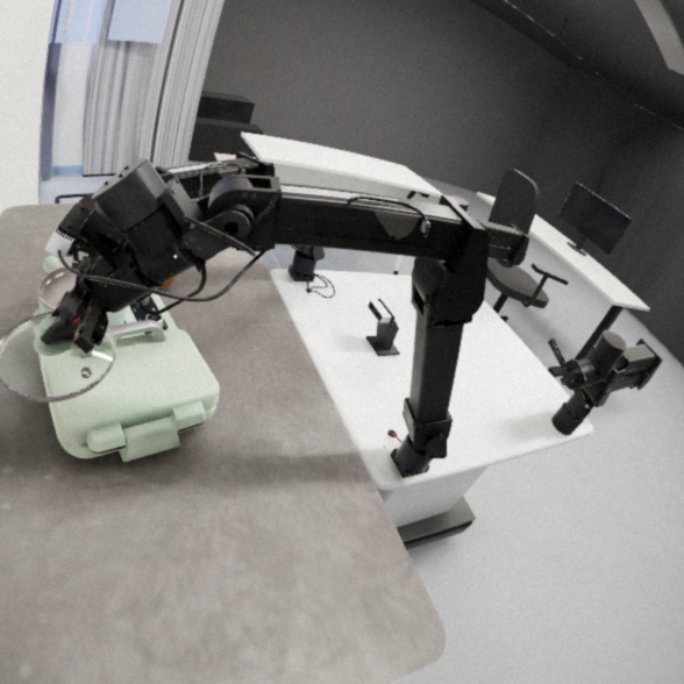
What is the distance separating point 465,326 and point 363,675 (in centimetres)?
96.4

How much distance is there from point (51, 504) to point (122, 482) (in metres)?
0.112

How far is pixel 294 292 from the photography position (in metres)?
1.087

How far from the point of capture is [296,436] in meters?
0.723

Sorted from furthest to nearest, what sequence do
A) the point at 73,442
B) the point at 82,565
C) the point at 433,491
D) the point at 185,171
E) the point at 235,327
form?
the point at 433,491 > the point at 235,327 > the point at 185,171 > the point at 73,442 > the point at 82,565

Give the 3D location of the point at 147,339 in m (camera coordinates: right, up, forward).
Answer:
(-0.317, 0.008, 0.658)

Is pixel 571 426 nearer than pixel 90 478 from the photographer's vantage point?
No

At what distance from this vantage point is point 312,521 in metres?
0.602

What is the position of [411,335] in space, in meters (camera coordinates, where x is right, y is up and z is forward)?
(0.174, 0.017, 1.085)

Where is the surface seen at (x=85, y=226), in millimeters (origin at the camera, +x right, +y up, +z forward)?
(-235, 112, 344)

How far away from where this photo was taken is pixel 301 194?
386 mm

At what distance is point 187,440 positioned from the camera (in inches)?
25.25

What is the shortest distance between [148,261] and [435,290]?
297mm

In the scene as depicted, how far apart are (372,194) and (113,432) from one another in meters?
0.441

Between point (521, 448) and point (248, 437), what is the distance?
1.913 ft

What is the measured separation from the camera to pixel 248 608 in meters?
0.466

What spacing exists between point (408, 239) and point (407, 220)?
0.074 ft

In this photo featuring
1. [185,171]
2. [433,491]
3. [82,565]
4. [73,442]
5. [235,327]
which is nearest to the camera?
[82,565]

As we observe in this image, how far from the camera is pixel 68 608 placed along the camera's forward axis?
1.229 feet

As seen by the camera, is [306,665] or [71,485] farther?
[71,485]

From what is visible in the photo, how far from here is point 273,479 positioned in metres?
0.639

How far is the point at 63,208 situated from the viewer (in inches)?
42.89

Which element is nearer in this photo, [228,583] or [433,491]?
[228,583]
